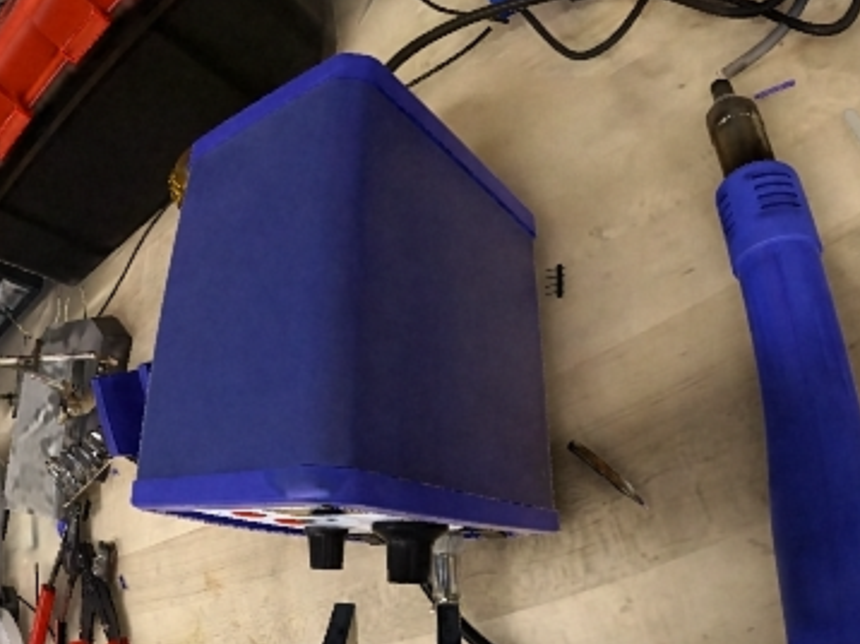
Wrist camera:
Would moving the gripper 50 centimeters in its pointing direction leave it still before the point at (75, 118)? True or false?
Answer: False.
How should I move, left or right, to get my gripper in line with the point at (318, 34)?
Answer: left
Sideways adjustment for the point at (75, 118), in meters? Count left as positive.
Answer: 0.266
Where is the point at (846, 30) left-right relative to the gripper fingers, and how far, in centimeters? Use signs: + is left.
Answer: -21.1
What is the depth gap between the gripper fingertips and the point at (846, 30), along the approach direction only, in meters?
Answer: 0.048
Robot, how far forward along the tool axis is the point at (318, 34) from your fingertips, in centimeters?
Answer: 26.1
